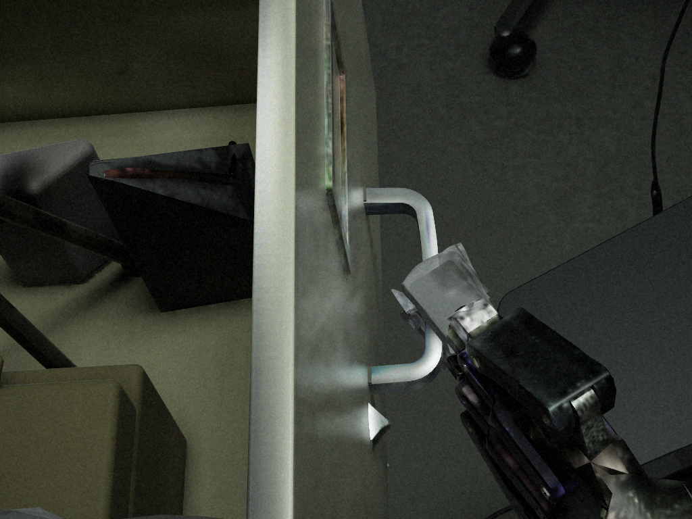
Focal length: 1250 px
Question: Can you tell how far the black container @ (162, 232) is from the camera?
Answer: The black container @ (162, 232) has a depth from the camera of 554 mm.

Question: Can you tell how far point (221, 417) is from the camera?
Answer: Point (221, 417) has a depth from the camera of 584 mm.

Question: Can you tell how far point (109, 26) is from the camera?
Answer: Point (109, 26) has a depth from the camera of 619 mm.

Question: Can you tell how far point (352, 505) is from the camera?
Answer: Point (352, 505) has a depth from the camera of 401 mm.

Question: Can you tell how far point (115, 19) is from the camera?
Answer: Point (115, 19) has a depth from the camera of 614 mm.

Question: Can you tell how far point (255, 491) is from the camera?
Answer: Point (255, 491) has a depth from the camera of 268 mm.

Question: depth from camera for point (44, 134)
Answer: The distance between the lens and point (44, 134) is 680 mm.

